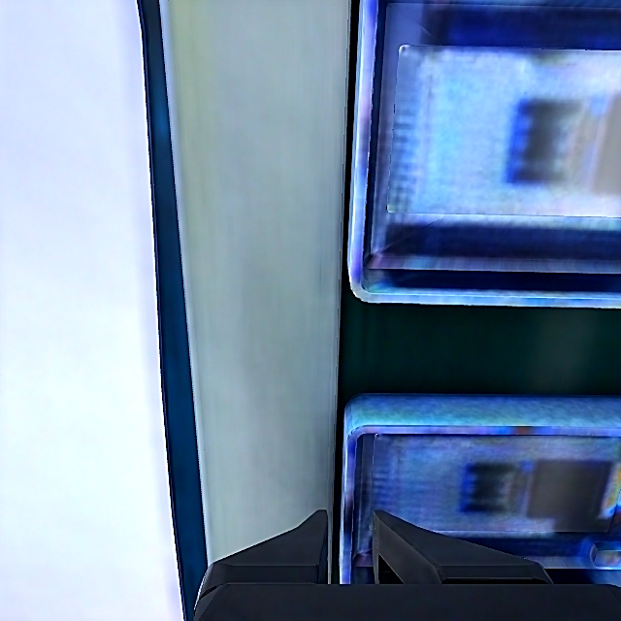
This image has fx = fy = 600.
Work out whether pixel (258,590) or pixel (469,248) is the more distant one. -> pixel (469,248)
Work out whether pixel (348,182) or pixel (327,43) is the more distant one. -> pixel (348,182)
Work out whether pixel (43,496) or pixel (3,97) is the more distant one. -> pixel (43,496)
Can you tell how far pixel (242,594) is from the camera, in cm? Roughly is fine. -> 9
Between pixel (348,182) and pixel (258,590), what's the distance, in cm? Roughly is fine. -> 10
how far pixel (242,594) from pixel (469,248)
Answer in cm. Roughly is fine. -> 10
